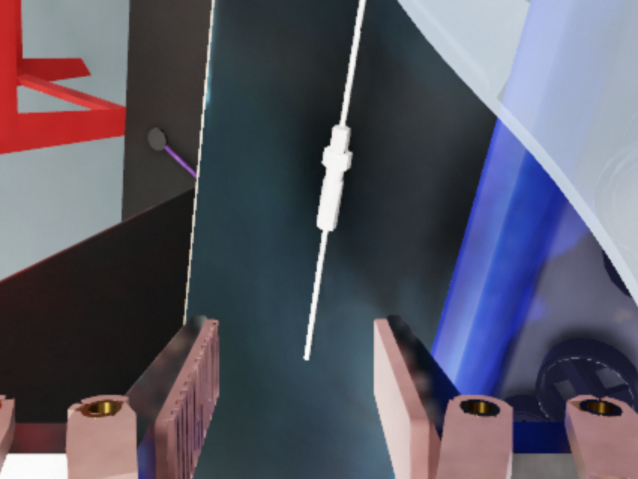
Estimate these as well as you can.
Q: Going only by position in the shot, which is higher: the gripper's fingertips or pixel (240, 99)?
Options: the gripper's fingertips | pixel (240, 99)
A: pixel (240, 99)
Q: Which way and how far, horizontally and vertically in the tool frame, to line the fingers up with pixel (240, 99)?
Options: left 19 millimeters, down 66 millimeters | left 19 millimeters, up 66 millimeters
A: left 19 millimeters, up 66 millimeters
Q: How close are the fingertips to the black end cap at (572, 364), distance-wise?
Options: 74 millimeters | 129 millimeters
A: 74 millimeters
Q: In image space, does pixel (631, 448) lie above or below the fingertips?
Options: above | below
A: below
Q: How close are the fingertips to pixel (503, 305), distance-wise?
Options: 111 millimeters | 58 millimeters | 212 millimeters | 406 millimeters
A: 58 millimeters
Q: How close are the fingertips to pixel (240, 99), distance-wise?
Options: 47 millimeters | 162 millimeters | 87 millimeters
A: 87 millimeters
